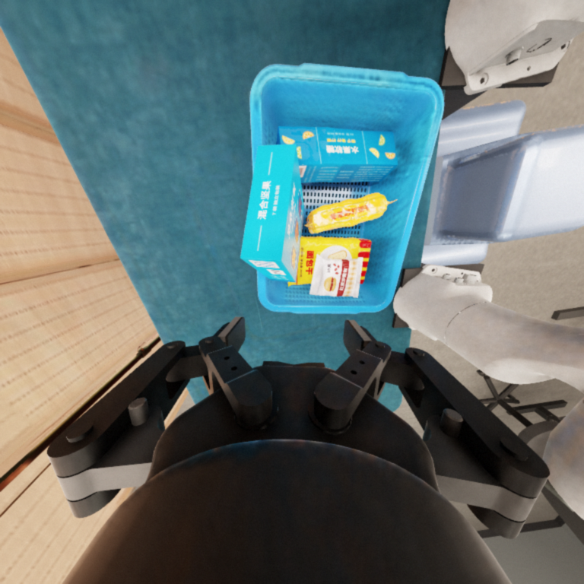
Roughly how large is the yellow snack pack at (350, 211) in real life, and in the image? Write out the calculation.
True size ≈ 15.7 cm
Endpoints: (307, 222), (392, 202)
Size in the image = √((392 - 307)² + (222 - 202)²) = 87 px
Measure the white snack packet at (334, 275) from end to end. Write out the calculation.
True size ≈ 9.7 cm
Endpoints: (313, 274), (360, 277)
Size in the image = √((360 - 313)² + (277 - 274)²) = 47 px
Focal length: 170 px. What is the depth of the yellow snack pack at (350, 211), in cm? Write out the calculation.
Distance = focal length · true size / size in the image = 170 · 15.7 / 87 = 30.7 cm
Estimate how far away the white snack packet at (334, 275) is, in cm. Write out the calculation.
Distance = focal length · true size / size in the image = 170 · 9.7 / 47 = 35.1 cm
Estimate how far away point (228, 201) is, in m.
0.357
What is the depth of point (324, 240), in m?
0.342
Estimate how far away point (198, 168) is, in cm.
33.4
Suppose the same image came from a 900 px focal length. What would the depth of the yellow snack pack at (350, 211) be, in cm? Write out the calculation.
Distance = focal length · true size / size in the image = 900 · 15.7 / 87 = 162.4 cm
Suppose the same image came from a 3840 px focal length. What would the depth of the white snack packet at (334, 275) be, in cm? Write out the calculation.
Distance = focal length · true size / size in the image = 3840 · 9.7 / 47 = 792.5 cm
